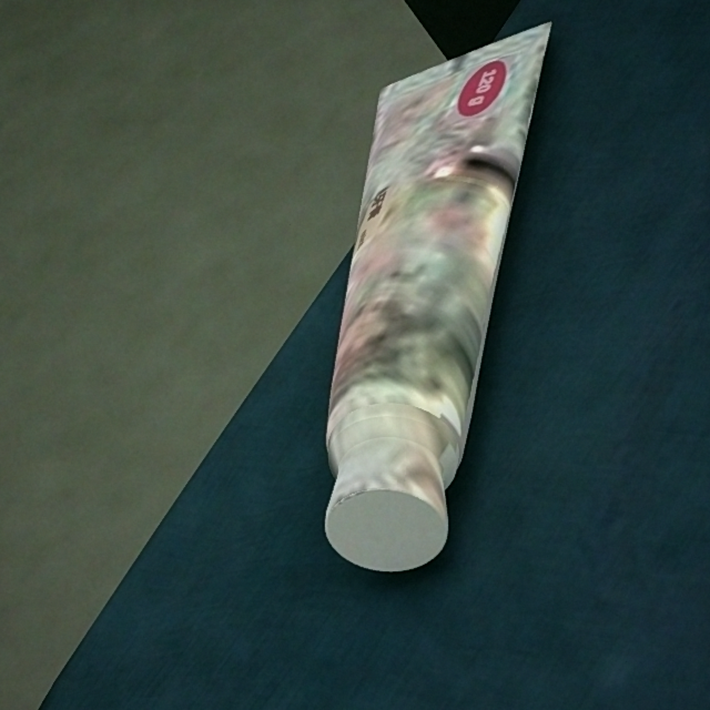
Please tell me the depth of pixel x=617, y=507 as seen from the camera.
Options: 97.3 cm | 56.4 cm
Answer:
56.4 cm
Please tell me the depth of pixel x=452, y=324 as seen from the camera.
Options: 60.4 cm | 39.5 cm | 92.4 cm
Answer:
60.4 cm
Please tell me the depth of pixel x=614, y=234 as seen from the camera.
Options: 43.9 cm | 62.8 cm
Answer:
62.8 cm
